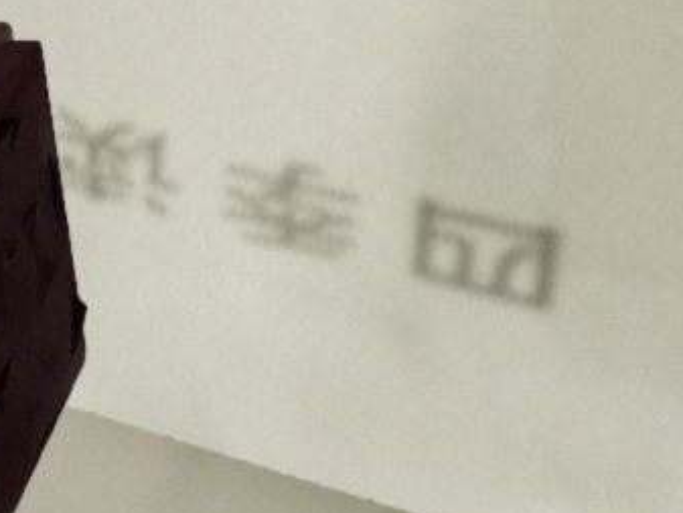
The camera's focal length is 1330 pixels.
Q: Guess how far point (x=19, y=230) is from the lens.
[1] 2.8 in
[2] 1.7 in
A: [1]
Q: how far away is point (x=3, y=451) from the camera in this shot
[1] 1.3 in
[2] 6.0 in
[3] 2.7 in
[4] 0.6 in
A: [3]
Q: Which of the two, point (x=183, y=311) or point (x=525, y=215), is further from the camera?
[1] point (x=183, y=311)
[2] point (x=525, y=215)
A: [1]
